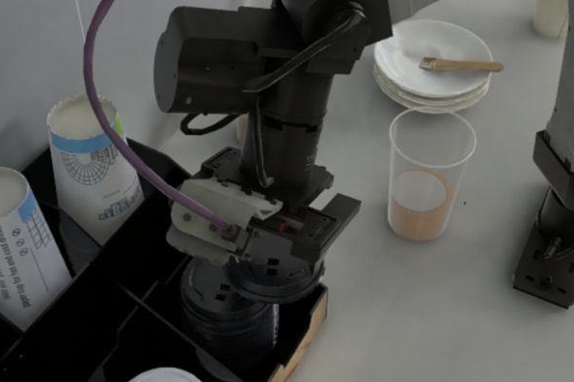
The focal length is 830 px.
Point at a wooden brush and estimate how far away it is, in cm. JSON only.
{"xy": [445, 64], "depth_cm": 110.5}
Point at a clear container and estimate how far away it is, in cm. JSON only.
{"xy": [426, 144], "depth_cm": 93.7}
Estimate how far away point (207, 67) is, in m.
0.562
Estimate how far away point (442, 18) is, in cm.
125.5
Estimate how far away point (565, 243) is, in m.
0.920
